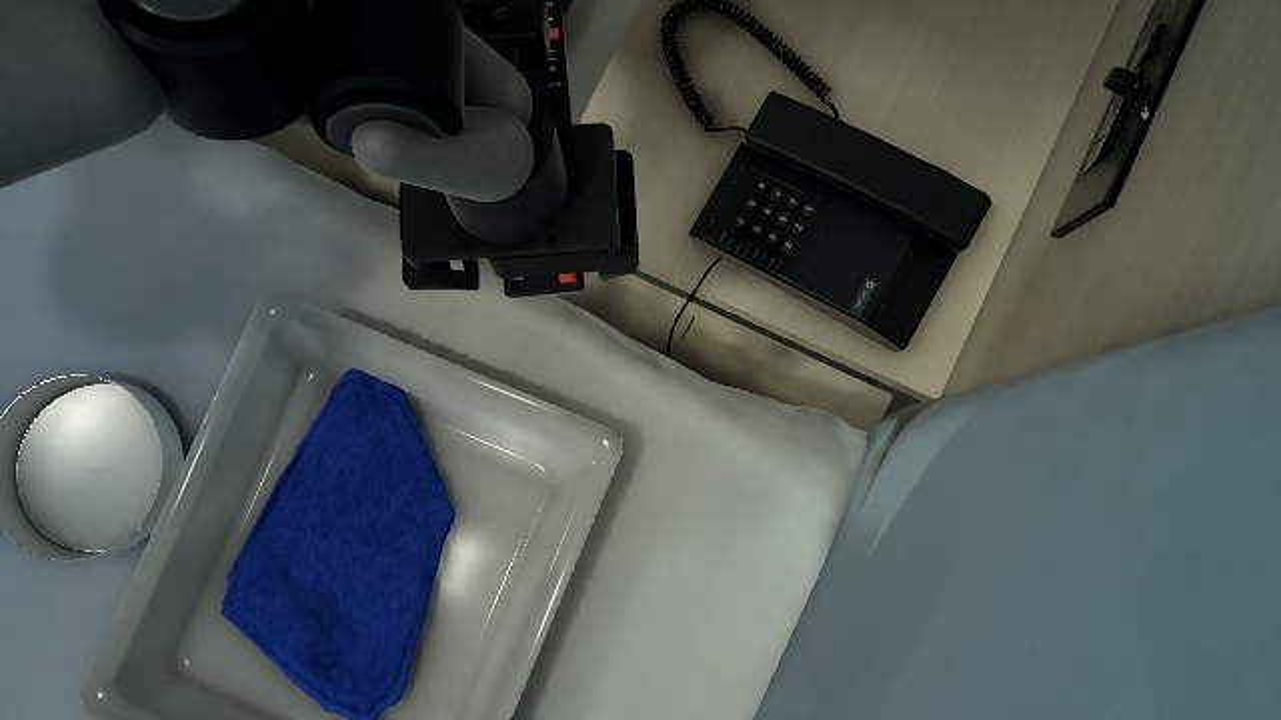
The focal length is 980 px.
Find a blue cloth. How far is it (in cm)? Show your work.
Position in the image: (303, 561)
Edge pixels: (291, 681), (419, 426)
Apparent size = sqrt((419 - 291)**2 + (681 - 426)**2) = 285 px
Actual size ~ 17.2 cm
Depth = focal length * actual size / apparent size = 980 * 17.2 / 285 = 59.1 cm
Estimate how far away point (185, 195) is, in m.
0.654
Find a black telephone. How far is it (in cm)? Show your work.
Position in the image: (773, 129)
Edge pixels: (756, 112), (978, 227)
Apparent size = sqrt((978 - 756)**2 + (227 - 112)**2) = 250 px
Actual size ~ 19.5 cm
Depth = focal length * actual size / apparent size = 980 * 19.5 / 250 = 76.4 cm
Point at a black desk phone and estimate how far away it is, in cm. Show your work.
Position in the image: (773, 199)
Edge pixels: (716, 185), (930, 303)
Apparent size = sqrt((930 - 716)**2 + (303 - 185)**2) = 244 px
Actual size ~ 19.6 cm
Depth = focal length * actual size / apparent size = 980 * 19.6 / 244 = 78.7 cm
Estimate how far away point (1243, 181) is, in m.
0.424
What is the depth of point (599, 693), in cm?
60.8
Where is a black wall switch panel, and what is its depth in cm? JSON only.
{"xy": [1095, 183], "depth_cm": 62.1}
